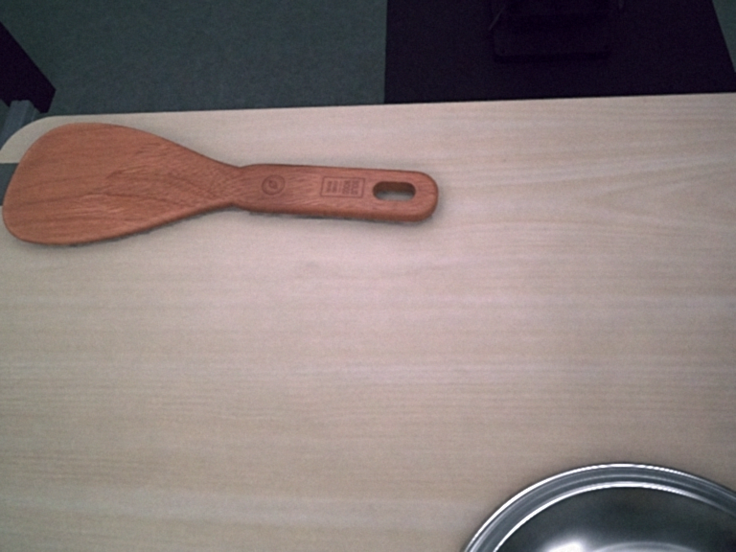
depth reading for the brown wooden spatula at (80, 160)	28.5 centimeters.
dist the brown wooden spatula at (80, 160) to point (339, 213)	14.2 centimeters.
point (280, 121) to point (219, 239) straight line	7.4 centimeters.
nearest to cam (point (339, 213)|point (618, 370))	Point (618, 370).
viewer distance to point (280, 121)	29.2 centimeters.
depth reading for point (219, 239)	26.4 centimeters.
